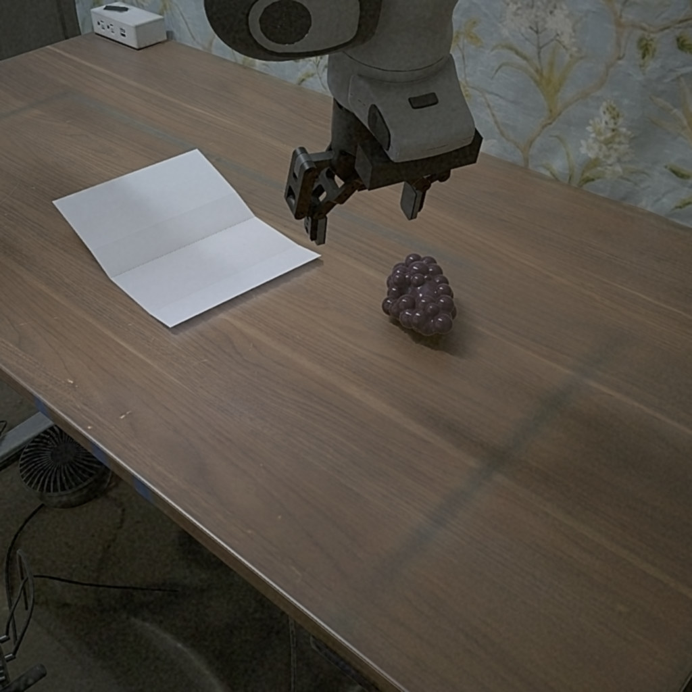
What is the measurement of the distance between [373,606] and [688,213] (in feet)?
2.33

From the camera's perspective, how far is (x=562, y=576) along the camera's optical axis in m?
0.71

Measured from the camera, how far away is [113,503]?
1.90 m

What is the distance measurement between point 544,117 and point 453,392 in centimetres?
50.5

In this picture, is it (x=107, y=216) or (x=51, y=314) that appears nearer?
(x=51, y=314)

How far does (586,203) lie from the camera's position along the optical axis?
1175mm

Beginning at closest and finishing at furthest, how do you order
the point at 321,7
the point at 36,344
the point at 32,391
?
the point at 321,7 < the point at 32,391 < the point at 36,344

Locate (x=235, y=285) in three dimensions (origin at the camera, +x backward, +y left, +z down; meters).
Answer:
(-1.024, 0.131, -0.072)

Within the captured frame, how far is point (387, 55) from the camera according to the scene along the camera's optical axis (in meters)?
0.59

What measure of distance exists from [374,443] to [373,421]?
0.03 meters

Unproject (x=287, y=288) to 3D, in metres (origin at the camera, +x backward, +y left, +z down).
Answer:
(-1.030, 0.070, -0.069)

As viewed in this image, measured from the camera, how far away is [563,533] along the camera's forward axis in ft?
2.45

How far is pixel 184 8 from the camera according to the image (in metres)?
1.61

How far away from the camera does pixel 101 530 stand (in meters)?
1.84

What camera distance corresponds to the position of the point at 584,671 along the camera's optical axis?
647 millimetres

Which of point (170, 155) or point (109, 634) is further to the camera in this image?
point (109, 634)

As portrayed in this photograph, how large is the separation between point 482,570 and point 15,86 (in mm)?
1224
